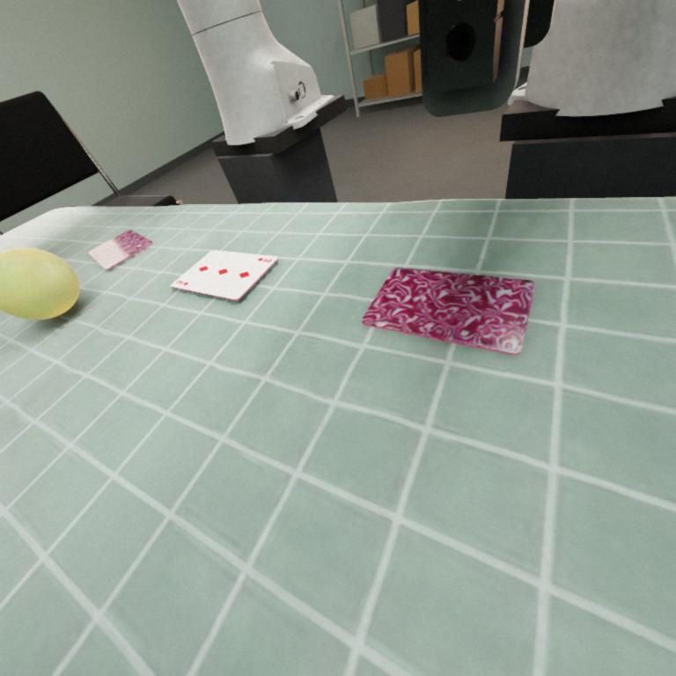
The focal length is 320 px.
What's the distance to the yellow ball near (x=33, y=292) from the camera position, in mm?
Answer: 260
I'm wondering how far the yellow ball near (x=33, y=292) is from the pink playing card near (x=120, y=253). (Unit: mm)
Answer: 121
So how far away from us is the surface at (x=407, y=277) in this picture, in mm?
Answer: 210
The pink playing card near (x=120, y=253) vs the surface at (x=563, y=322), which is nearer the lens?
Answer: surface at (x=563, y=322)
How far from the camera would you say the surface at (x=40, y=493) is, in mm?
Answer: 168
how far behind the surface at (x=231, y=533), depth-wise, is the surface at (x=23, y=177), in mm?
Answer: 1079
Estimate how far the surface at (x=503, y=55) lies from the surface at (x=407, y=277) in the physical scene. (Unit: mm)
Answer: 141
